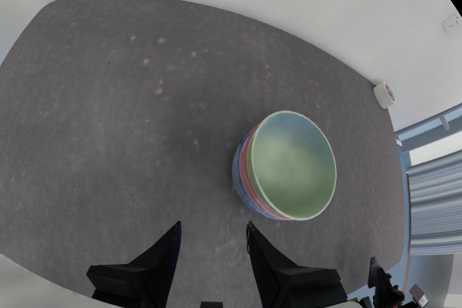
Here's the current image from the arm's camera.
The Euclidean distance from the gripper fingertips to point (272, 150) is 19.5 centimeters.
Compared with the jaws, the blue bowl at (235, 176) is off to the right.
To touch point (55, 123), the robot must shift its gripper 28.0 centimeters to the left, 7.0 centimeters up and 14.4 centimeters forward.
To be in line with the green bowl at (308, 163), the fingertips should slide 15.1 centimeters to the right.
